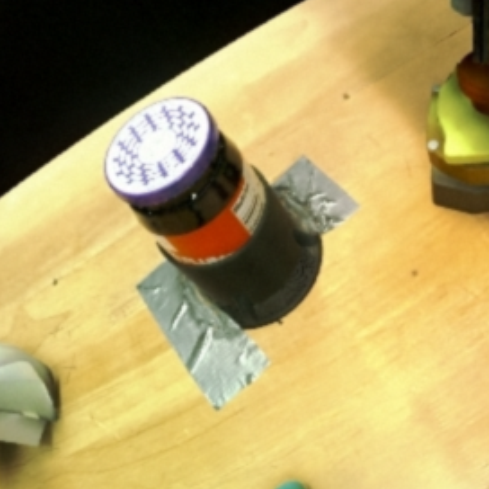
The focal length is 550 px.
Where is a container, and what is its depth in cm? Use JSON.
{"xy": [198, 223], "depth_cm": 28.7}
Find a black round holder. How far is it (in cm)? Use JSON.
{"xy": [214, 322], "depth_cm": 36.3}
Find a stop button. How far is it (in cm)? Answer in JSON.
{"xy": [480, 164], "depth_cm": 32.1}
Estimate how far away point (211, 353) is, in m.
0.355
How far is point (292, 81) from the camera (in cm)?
48.2
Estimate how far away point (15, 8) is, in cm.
61.1
